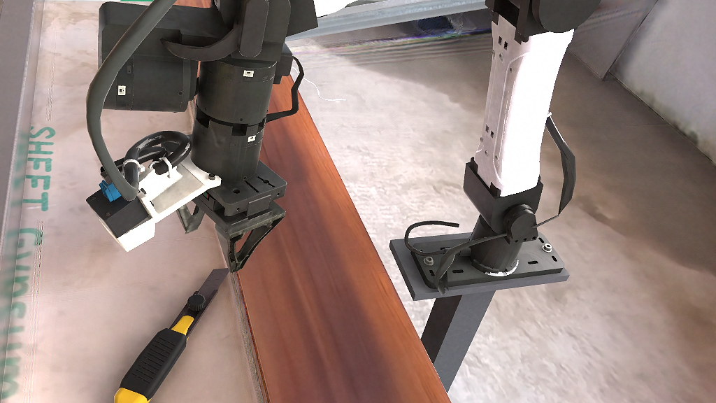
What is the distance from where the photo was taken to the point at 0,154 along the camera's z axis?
708 millimetres

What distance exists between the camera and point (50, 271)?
0.646 metres

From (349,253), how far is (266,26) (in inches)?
15.10

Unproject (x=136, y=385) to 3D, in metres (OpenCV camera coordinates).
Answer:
(-0.205, 0.170, 0.536)

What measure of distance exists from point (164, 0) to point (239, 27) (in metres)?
0.065

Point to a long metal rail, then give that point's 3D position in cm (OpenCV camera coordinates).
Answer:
(333, 23), at (-9.4, -67.4, 219.1)

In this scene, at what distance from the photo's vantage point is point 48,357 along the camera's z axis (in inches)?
22.32

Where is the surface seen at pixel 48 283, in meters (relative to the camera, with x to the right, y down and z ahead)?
(-0.339, 0.089, 0.634)

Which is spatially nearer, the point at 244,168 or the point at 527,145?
the point at 244,168

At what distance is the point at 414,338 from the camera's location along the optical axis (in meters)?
0.633

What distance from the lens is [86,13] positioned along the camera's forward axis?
1.140m

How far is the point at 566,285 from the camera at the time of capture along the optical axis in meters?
2.030

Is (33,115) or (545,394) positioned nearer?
(33,115)

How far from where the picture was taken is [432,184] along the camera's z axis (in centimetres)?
234.9

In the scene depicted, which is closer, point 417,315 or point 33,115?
point 33,115

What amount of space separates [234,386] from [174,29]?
1.142 ft

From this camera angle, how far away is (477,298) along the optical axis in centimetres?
78.2

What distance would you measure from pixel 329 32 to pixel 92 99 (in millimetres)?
1966
